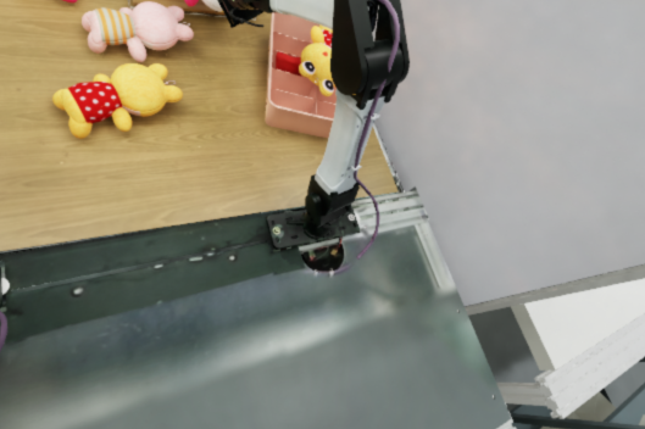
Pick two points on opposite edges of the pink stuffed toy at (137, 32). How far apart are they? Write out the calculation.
Real span ≈ 11.0 cm
Opposite edges: (134, 7), (142, 61)
Span in pixels = √((142 − 134)² + (61 − 7)²) = 55 px
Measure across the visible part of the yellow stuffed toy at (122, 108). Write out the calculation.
Real span ≈ 9.8 cm
Opposite edges: (110, 79), (130, 127)
Span in pixels = √((130 − 110)² + (127 − 79)²) = 52 px
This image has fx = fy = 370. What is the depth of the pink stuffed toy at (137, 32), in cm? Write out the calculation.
Depth = focal length × real span ÷ span in pixels = 370 × 11.0 ÷ 55 = 74.0 cm
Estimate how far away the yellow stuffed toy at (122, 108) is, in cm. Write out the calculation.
Depth = focal length × real span ÷ span in pixels = 370 × 9.8 ÷ 52 = 69.7 cm
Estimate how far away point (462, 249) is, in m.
0.838
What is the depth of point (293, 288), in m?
0.714
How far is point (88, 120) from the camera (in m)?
0.653
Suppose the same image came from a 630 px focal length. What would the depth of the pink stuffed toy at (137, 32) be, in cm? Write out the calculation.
Depth = focal length × real span ÷ span in pixels = 630 × 11.0 ÷ 55 = 126.0 cm
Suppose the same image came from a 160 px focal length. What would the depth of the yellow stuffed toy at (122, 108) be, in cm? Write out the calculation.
Depth = focal length × real span ÷ span in pixels = 160 × 9.8 ÷ 52 = 30.2 cm
